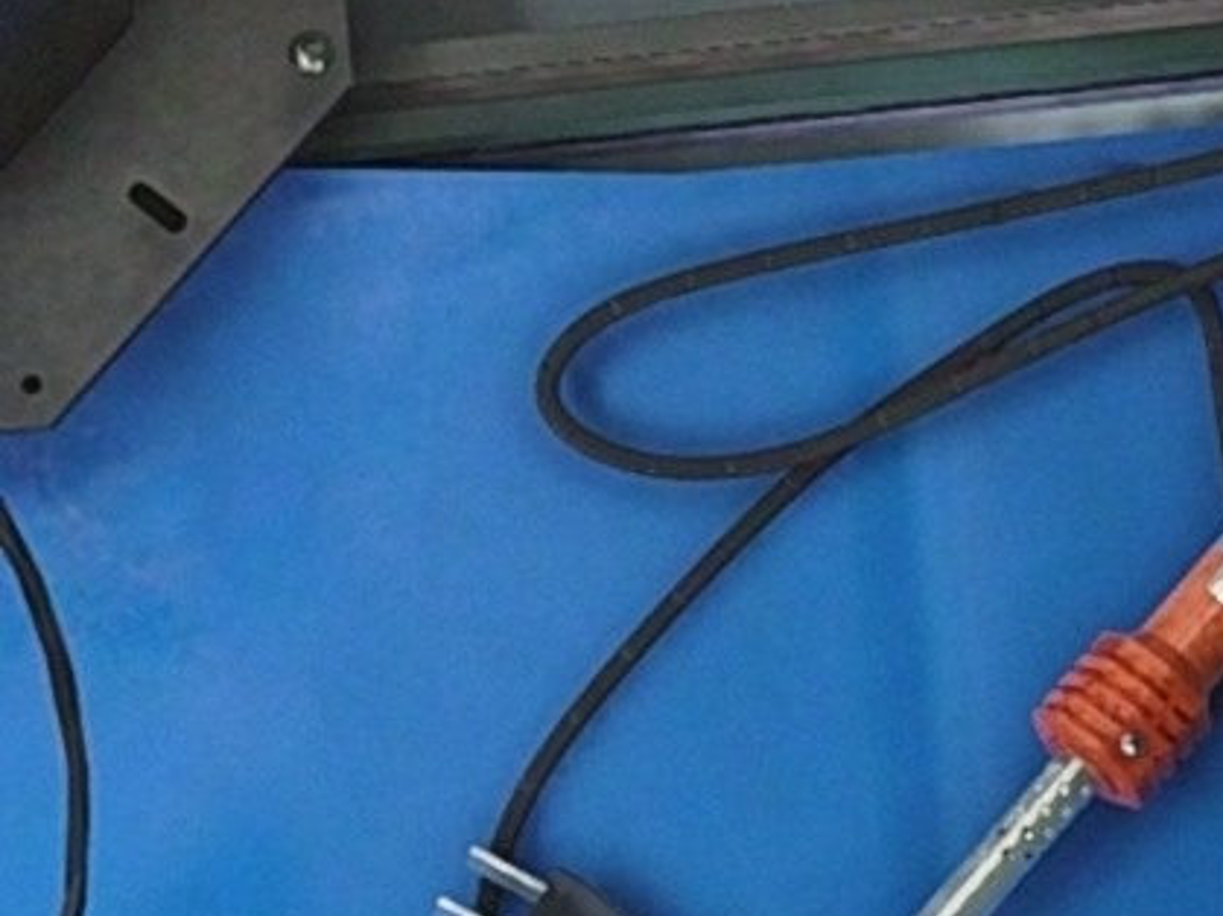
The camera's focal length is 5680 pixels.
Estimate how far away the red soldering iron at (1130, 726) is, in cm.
102.9
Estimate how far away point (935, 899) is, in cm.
103.0
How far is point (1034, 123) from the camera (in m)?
1.084
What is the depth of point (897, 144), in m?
1.085
